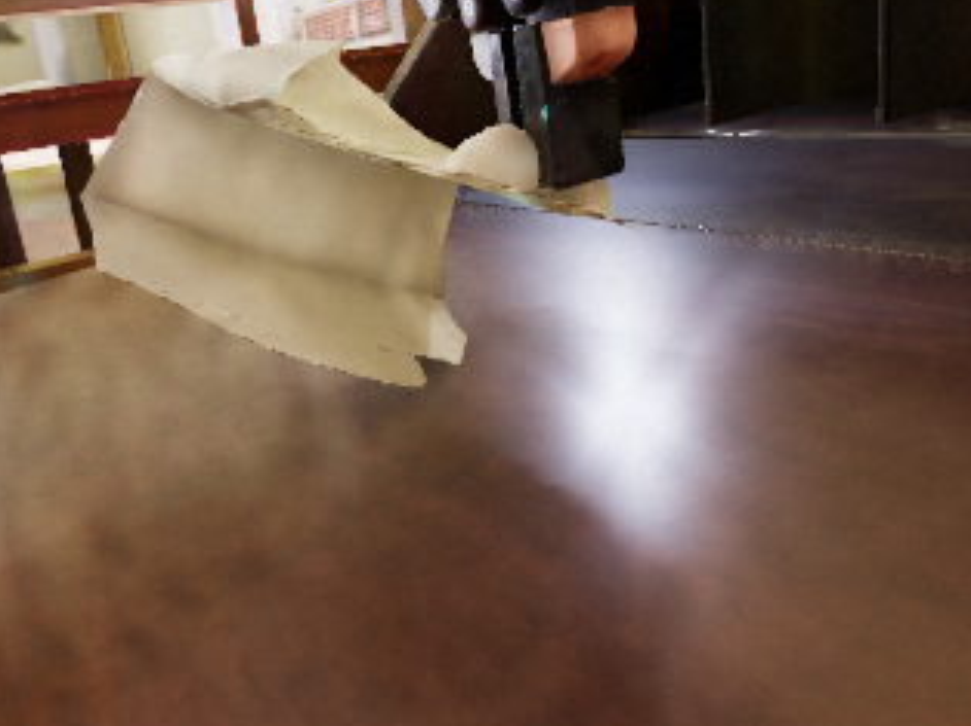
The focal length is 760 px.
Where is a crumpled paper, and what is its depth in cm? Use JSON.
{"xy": [313, 171], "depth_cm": 23.7}
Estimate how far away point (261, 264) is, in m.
0.226
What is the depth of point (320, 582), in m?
0.145
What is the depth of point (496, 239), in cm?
35.7
